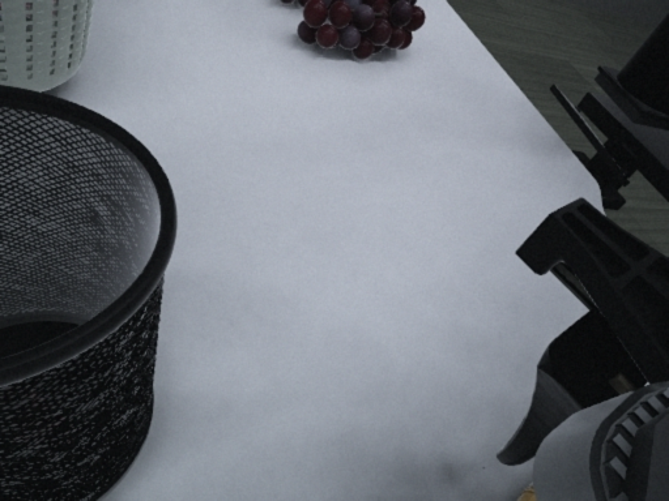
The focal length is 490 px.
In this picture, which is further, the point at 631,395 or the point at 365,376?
the point at 365,376

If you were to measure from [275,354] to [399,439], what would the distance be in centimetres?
6.6

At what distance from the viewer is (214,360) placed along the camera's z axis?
212mm

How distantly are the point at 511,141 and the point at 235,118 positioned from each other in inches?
9.68

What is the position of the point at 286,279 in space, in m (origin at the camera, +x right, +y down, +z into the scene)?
(-0.025, 0.015, 0.253)

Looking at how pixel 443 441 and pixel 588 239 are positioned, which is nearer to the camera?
pixel 588 239

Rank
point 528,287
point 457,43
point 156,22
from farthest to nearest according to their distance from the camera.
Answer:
point 457,43, point 156,22, point 528,287

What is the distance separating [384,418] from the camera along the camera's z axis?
220 mm

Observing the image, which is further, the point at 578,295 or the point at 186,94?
the point at 186,94

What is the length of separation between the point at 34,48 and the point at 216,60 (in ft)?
0.467

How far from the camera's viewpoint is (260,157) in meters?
0.311

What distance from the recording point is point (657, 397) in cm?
6.5

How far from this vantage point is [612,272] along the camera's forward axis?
0.140m

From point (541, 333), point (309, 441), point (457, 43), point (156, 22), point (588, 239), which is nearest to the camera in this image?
point (588, 239)

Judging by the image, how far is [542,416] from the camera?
0.514 feet

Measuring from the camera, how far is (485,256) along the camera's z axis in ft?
1.040

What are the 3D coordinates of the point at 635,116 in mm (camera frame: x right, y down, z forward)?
(272, -121, 443)

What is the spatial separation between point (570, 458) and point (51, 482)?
0.420 feet

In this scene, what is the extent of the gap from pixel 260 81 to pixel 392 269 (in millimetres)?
186

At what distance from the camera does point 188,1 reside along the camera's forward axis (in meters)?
0.414

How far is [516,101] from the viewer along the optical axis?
0.494 metres

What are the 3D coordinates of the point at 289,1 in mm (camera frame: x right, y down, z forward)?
(-43, -235, 463)

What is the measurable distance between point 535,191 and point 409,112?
0.120 metres
